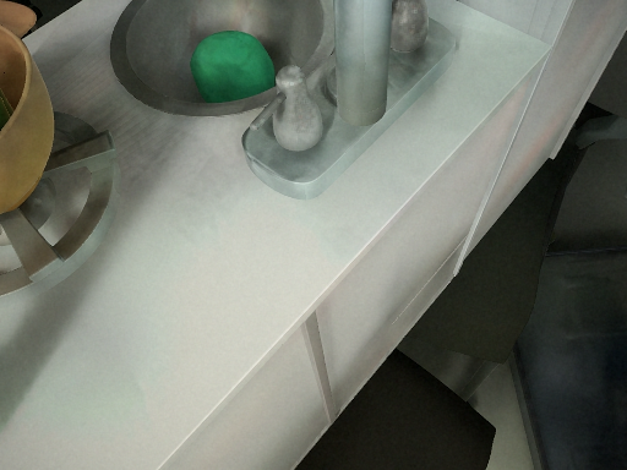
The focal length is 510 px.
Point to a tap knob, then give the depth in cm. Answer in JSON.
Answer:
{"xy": [301, 111], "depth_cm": 26.4}

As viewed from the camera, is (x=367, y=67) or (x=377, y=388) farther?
(x=377, y=388)

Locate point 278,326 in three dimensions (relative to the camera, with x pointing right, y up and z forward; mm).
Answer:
(-18, -46, 258)

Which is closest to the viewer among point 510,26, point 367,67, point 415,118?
point 367,67

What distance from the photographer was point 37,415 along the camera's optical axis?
244mm

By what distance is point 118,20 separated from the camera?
377 millimetres

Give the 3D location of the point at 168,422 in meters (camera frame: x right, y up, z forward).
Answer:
(-0.068, -0.088, 0.239)

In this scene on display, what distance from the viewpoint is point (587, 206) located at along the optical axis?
49.41 inches

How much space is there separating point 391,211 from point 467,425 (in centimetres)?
46.7

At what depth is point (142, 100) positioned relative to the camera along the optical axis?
336 millimetres

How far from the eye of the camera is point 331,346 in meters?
0.38

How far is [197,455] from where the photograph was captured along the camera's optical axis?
0.919 feet

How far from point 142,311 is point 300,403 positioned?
0.613 ft

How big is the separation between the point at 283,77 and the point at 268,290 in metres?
0.11

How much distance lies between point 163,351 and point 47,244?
0.268 ft

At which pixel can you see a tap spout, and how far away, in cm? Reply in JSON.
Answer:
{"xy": [369, 32], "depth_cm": 16.7}

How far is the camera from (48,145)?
0.26 metres

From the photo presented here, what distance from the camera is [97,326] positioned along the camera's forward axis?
0.867 feet

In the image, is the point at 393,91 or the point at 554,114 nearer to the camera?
the point at 393,91
